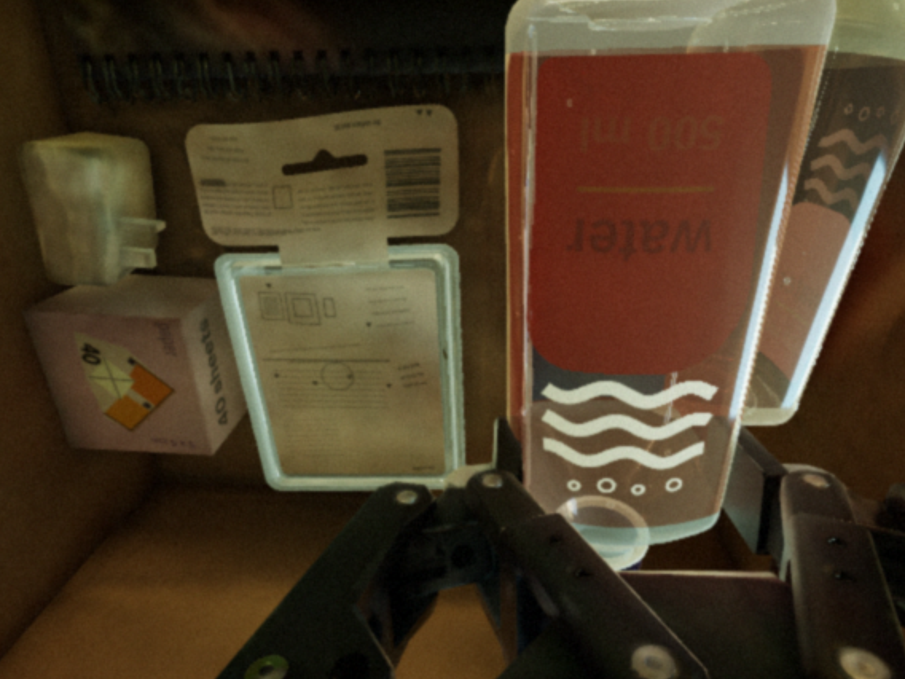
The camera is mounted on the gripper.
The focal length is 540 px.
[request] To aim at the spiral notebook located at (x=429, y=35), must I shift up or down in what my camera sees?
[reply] Up
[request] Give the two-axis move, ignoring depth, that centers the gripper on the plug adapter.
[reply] Left 18.1cm and up 5.8cm
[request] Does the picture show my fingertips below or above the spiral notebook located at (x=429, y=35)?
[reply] Below
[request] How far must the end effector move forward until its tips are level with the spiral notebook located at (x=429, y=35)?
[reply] Roughly 5.5cm
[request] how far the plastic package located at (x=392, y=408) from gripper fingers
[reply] Roughly 11.3cm
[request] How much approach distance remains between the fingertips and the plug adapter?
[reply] Roughly 3.3cm
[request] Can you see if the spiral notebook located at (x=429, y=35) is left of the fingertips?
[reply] Yes
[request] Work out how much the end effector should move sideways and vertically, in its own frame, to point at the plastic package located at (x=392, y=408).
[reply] Left 8.4cm and down 2.0cm
